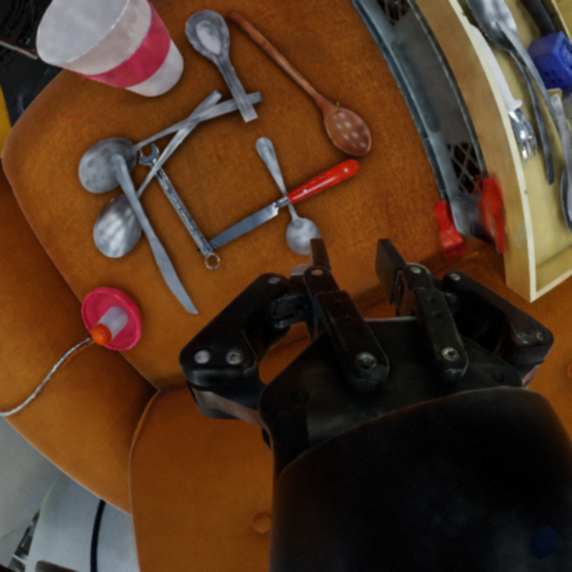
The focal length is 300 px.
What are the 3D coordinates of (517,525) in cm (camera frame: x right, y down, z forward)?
(2.9, 3.0, 2.0)

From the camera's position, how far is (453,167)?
0.286 metres

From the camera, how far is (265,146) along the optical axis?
0.977 feet

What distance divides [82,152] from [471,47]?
420 millimetres

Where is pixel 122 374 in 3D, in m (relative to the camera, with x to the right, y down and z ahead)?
(-0.264, 0.142, 0.413)

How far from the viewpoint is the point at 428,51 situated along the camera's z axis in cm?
20.0

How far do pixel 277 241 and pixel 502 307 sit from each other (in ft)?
0.898

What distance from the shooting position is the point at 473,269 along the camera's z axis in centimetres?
33.7

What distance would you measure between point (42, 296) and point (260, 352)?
415 millimetres

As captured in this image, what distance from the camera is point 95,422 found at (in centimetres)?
34.7

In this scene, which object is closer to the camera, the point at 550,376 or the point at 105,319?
the point at 550,376

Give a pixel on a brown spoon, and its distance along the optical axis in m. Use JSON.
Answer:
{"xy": [350, 128], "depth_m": 0.290}

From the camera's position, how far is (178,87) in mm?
269

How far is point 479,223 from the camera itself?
26.3 cm

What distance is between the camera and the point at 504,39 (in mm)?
145

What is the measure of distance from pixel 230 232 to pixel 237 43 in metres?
0.227

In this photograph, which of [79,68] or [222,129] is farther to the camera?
[222,129]

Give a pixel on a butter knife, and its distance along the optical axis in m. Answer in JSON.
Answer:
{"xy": [122, 177], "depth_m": 0.282}

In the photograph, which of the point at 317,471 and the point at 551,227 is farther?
the point at 551,227

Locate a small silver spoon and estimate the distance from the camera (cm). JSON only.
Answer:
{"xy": [301, 228], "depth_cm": 32.8}
